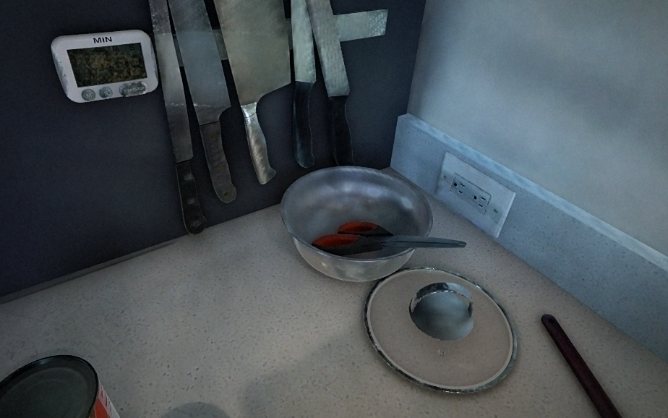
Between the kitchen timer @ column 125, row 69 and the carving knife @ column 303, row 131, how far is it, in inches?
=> 9.6
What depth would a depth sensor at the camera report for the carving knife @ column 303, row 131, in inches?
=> 22.5
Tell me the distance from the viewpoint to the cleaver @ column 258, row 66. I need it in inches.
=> 19.1
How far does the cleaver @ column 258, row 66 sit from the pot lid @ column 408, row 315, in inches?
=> 13.4
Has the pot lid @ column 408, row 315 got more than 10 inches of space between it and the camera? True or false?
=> True
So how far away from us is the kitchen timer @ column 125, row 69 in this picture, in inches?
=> 15.4
